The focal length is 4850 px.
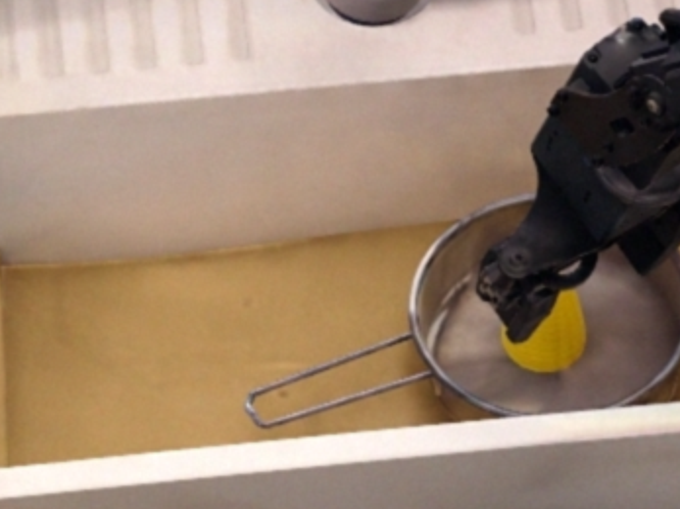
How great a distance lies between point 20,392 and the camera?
1841mm

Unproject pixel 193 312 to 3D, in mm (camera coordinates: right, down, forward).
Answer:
(-57, 22, 1870)

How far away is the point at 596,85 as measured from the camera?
5.536 ft

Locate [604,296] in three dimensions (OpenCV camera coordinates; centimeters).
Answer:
(10.2, 1.6, 186.5)

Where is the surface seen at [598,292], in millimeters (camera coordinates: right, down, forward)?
(100, 15, 1867)

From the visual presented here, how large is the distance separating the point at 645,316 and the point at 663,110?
22.2 cm

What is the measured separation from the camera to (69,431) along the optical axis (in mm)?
1832

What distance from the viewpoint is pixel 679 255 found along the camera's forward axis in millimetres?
1832

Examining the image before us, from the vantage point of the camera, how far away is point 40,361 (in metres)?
1.852

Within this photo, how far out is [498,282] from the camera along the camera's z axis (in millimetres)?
1748

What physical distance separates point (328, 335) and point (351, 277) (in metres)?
0.030

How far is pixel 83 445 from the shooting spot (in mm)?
1828

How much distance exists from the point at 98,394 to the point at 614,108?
0.902 feet

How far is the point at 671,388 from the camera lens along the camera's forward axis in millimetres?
1823

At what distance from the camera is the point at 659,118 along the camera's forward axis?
5.435 ft
